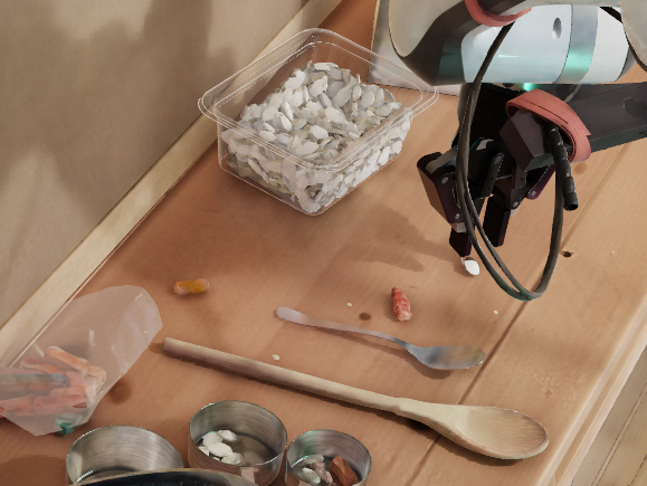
**So how far away from us is the spot at pixel [553, 187] in this picture?
Options: 11.8ft | 7.0ft**
7.0ft

**Please report the distance between the lens and the metal spoon near [455, 360].
Options: 0.6ft | 1.4ft | 2.9ft | 6.3ft**
6.3ft

**How far is the wooden spoon near [498, 440] from where the picture was taken?
Options: 2.2ft | 6.1ft | 10.2ft | 3.6ft**
6.1ft

